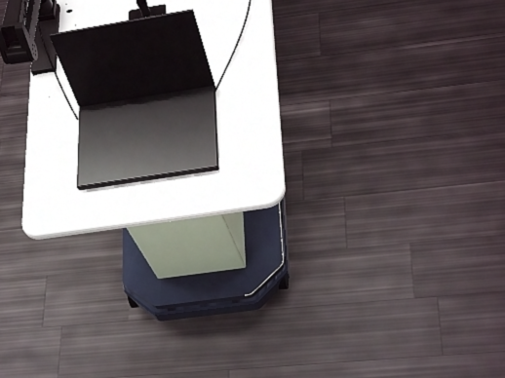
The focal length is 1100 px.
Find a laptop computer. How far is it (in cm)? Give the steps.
Pixel: (148, 80)
Edges: (125, 20), (153, 180)
Apparent size = √((153 - 125)² + (180 - 20)²) = 162 px
True size ≈ 41.1 cm
Depth = focal length × true size / apparent size = 1100 × 41.1 / 162 = 279.1 cm
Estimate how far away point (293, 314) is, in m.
3.409
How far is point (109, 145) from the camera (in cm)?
290.8
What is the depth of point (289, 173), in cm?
364.5
